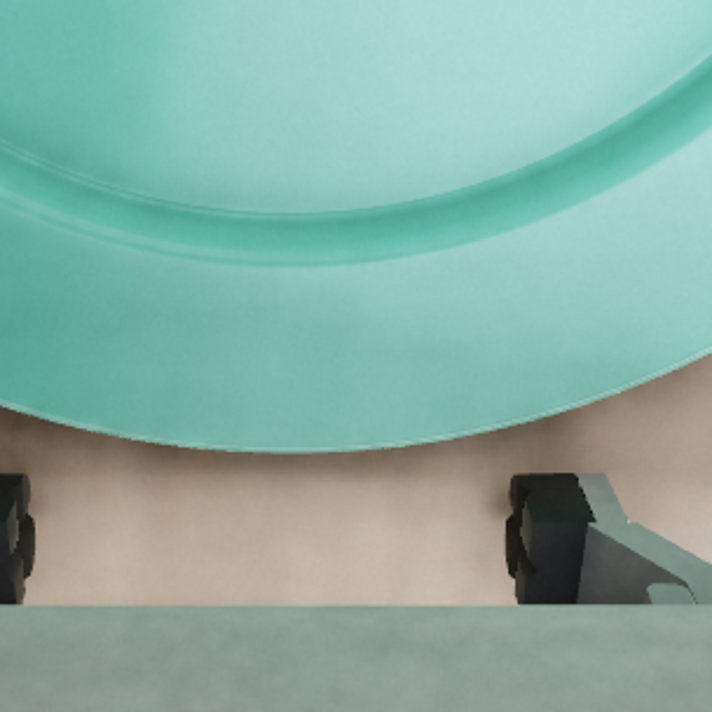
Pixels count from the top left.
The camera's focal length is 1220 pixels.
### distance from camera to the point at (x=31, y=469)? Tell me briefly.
The camera is separated from the point at (x=31, y=469) by 202 millimeters.

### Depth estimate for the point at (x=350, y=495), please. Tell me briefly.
Relative to the camera, the point at (x=350, y=495) sits at a depth of 208 millimeters.

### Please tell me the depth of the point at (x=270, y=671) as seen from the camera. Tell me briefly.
From the viewpoint of this photo, the point at (x=270, y=671) is 136 millimeters away.

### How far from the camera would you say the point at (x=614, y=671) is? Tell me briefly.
Relative to the camera, the point at (x=614, y=671) sits at a depth of 138 millimeters.

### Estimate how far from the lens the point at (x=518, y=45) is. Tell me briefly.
The estimated depth of the point at (x=518, y=45) from the camera is 172 millimeters.

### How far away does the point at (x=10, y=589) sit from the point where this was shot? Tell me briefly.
The camera is separated from the point at (x=10, y=589) by 182 millimeters.

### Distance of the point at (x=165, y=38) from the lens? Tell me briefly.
The point at (x=165, y=38) appears at a camera distance of 168 millimeters.

